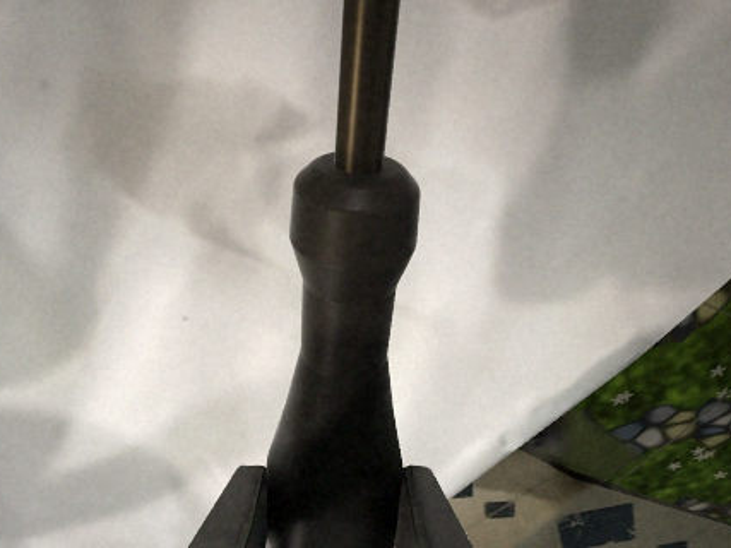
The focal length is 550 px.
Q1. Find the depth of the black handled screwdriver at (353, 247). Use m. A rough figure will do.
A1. 0.06 m

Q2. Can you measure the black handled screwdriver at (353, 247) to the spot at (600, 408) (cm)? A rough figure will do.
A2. 96 cm

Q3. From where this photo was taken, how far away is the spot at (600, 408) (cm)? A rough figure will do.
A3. 91 cm

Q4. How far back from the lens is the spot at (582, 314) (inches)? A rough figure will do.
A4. 7 in

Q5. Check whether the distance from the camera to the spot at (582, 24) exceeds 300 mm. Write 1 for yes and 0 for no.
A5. 0

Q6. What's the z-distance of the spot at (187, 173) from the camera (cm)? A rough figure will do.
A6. 14 cm

